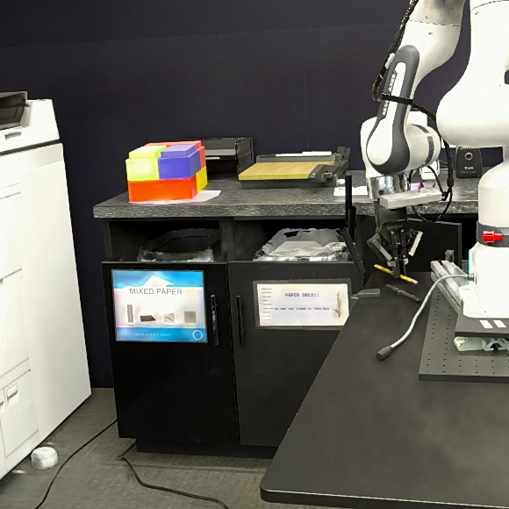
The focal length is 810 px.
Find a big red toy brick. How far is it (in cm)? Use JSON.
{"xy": [180, 187], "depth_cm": 243.1}
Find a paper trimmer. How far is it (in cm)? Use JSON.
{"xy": [300, 164], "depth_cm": 270.4}
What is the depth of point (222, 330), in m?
2.445
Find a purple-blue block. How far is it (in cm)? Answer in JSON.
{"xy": [175, 162], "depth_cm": 241.7}
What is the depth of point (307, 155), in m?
2.765
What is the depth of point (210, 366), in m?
2.479
